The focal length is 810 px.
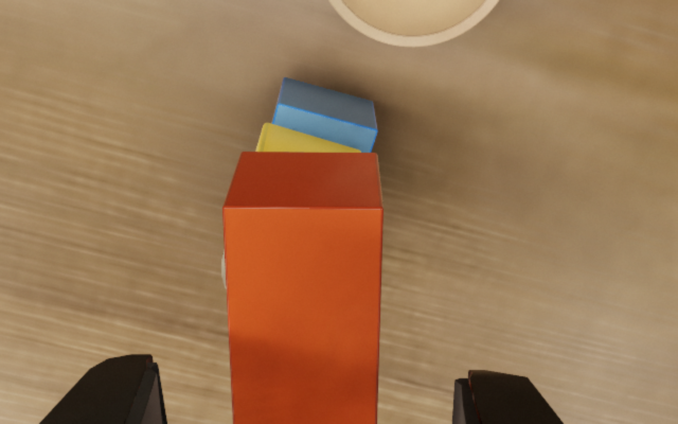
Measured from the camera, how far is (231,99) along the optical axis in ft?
0.846

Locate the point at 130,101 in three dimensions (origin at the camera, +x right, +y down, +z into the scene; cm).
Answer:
(-6.6, -3.5, 25.8)

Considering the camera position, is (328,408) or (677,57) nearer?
(328,408)

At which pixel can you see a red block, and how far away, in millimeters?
[316,212], 144 millimeters

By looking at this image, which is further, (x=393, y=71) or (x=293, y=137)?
(x=393, y=71)

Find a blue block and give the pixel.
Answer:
[313,112]

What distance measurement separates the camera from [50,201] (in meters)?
0.272

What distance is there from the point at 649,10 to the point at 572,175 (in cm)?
5.7

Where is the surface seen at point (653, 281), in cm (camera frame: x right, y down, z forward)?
(11.1, 2.5, 28.6)

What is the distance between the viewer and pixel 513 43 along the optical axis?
251 mm

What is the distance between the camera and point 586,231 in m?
0.278

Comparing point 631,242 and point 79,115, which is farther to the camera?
point 631,242

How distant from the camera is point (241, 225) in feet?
0.476

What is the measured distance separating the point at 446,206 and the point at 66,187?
0.419 ft

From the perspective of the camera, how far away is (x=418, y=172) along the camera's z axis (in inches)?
10.57

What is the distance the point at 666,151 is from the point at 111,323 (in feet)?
0.659

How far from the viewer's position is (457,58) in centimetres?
25.3

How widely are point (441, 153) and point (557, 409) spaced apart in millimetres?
115

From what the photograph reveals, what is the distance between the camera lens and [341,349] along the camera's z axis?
0.512ft
